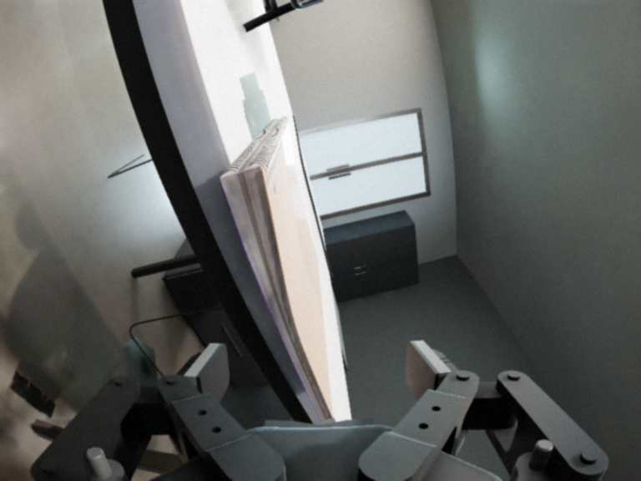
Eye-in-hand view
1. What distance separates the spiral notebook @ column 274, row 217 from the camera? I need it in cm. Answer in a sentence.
The range from the camera to the spiral notebook @ column 274, row 217 is 14.8 centimeters.
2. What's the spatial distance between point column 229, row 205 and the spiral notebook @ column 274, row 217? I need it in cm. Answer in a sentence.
The distance of point column 229, row 205 from the spiral notebook @ column 274, row 217 is about 2.2 centimeters.
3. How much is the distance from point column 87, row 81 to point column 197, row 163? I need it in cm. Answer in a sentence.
Between point column 87, row 81 and point column 197, row 163, the distance is 124.0 centimeters.
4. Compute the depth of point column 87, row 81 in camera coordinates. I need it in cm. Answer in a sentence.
Judging by eye, point column 87, row 81 is 86.8 centimeters from the camera.
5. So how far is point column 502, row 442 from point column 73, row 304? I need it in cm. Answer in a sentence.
Measured point to point, point column 502, row 442 and point column 73, row 304 are 101.4 centimeters apart.
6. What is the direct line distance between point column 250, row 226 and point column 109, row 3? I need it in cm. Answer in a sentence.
From point column 250, row 226 to point column 109, row 3 it is 17.8 centimeters.
